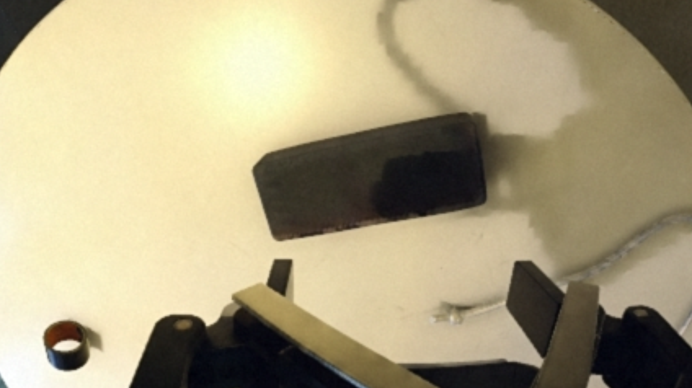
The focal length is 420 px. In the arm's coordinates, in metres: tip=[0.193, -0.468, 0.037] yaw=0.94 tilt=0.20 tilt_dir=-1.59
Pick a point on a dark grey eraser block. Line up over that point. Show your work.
Dark grey eraser block: pixel (307, 175)
Going straight down, the gripper lands at: (401, 206)
Gap right in the image: about -0.051 m
Gap up in the image: about 0.014 m
Image right, in the arm's axes = (cos(yaw), sin(yaw)) = (cos(0.94), sin(0.94)) = (0.590, 0.808)
Image up, in the arm's axes = (-sin(yaw), cos(yaw)) = (-0.808, 0.590)
Move = gap right * image right + gap up * image up = -0.051 * (0.590, 0.808) + 0.014 * (-0.808, 0.590) = (-0.041, -0.033) m
New position = tip + move = (0.193, -0.468) + (-0.041, -0.033) = (0.152, -0.501) m
Distance to move = sqrt((-0.041)^2 + (-0.033)^2) = 0.053 m
Lined up before the move (within 0.02 m)? 0.053 >= 0.02, so no
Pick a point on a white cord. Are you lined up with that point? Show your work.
White cord: pixel (635, 240)
Going straight down, the gripper lands at: (401, 206)
Gap right in the image: about 0.167 m
Gap up in the image: about -0.019 m
Image right, in the arm's axes = (cos(yaw), sin(yaw)) = (cos(0.94), sin(0.94)) = (0.590, 0.808)
Image up, in the arm's axes = (-sin(yaw), cos(yaw)) = (-0.808, 0.590)
Move = gap right * image right + gap up * image up = 0.167 * (0.590, 0.808) + (-0.019) * (-0.808, 0.590) = (0.114, 0.124) m
New position = tip + move = (0.193, -0.468) + (0.114, 0.124) = (0.307, -0.344) m
Distance to move = sqrt(0.114^2 + 0.124^2) = 0.168 m
Lined up (within 0.02 m)? 0.168 >= 0.02, so no
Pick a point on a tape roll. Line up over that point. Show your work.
Tape roll: pixel (77, 354)
Going straight down, the gripper lands at: (401, 206)
Gap right in the image: about -0.273 m
Gap up in the image: about -0.171 m
Image right, in the arm's axes = (cos(yaw), sin(yaw)) = (cos(0.94), sin(0.94)) = (0.590, 0.808)
Image up, in the arm's axes = (-sin(yaw), cos(yaw)) = (-0.808, 0.590)
Move = gap right * image right + gap up * image up = -0.273 * (0.590, 0.808) + (-0.171) * (-0.808, 0.590) = (-0.023, -0.321) m
New position = tip + move = (0.193, -0.468) + (-0.023, -0.321) = (0.170, -0.789) m
Distance to move = sqrt((-0.023)^2 + (-0.321)^2) = 0.322 m
Lined up before the move (within 0.02 m)? 0.322 >= 0.02, so no
